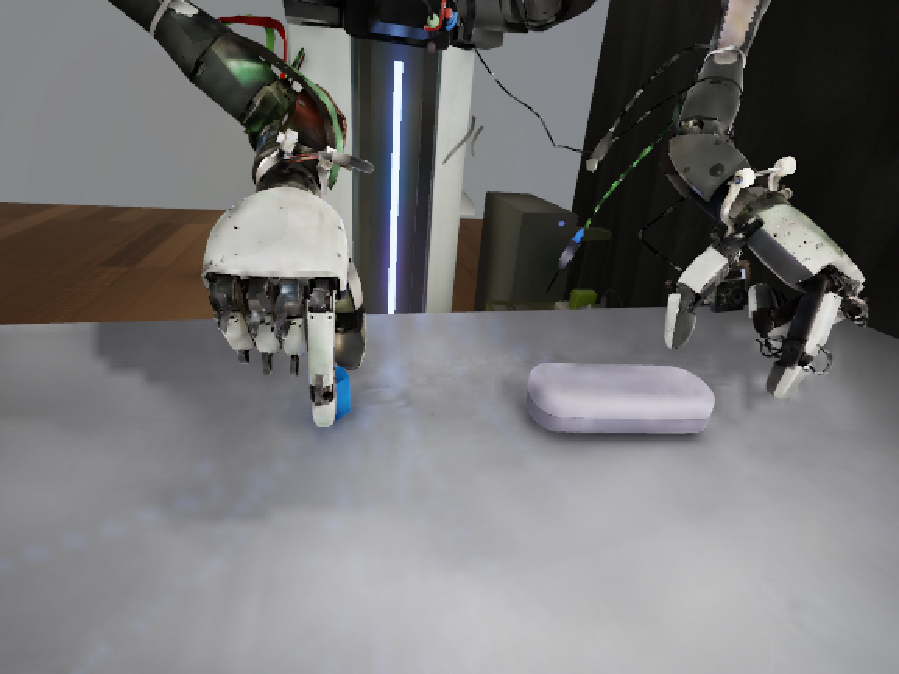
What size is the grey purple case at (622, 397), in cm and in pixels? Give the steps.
True span ≈ 15.8 cm
Edges: (525, 397), (713, 397)
Apparent span = 713 - 525 = 188 px
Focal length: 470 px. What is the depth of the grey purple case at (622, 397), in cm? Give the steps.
Depth = focal length · true span / apparent span = 470 · 15.8 / 188 = 39.5 cm
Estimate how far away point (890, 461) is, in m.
0.399
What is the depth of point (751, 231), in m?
0.428
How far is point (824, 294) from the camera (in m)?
0.368
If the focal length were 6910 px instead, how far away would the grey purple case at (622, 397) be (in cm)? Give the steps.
Depth = focal length · true span / apparent span = 6910 · 15.8 / 188 = 580.7 cm
